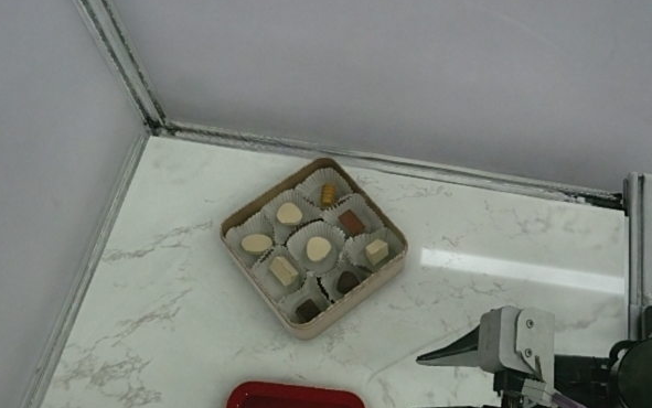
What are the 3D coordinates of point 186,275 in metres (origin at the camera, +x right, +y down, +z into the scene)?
(-0.182, 0.096, 0.839)

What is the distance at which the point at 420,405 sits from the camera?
0.73 metres

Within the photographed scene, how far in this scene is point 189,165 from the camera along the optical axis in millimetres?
922

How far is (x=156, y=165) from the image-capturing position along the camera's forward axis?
92.5 cm

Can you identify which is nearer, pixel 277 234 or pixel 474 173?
pixel 277 234

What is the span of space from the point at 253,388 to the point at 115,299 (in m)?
0.22

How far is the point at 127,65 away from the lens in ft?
2.86

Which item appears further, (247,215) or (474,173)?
(474,173)

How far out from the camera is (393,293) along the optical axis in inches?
31.72

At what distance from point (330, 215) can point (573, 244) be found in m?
0.34

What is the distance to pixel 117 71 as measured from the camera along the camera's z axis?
2.907 ft

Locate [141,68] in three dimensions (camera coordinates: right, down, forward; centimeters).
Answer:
(-25.4, -18.7, 90.8)

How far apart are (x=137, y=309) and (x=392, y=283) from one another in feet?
1.09

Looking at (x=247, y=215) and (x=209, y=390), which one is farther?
(x=247, y=215)

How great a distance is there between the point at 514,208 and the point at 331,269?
27.5 centimetres

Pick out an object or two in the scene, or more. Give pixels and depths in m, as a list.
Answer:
- white paper cup [311,188]: 0.884 m

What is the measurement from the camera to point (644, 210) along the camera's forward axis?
0.84 metres

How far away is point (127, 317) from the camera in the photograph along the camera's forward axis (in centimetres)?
81.6
